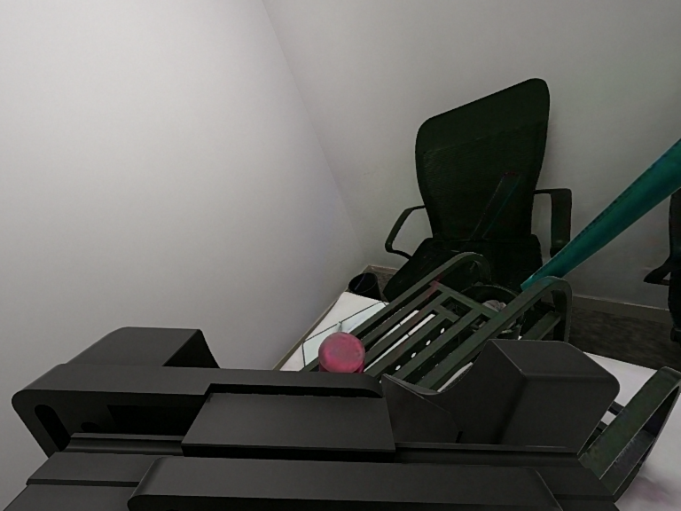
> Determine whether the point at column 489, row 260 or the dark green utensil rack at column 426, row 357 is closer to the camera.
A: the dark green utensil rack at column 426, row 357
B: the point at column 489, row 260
A
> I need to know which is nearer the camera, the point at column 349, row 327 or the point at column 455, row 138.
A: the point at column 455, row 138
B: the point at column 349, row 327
B
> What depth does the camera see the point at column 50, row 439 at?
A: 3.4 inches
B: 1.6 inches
B
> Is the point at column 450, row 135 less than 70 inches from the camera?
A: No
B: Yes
B
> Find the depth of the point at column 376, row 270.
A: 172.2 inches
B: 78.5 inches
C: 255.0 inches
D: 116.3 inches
B
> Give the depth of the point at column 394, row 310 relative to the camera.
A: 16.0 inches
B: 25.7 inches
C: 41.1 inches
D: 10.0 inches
D
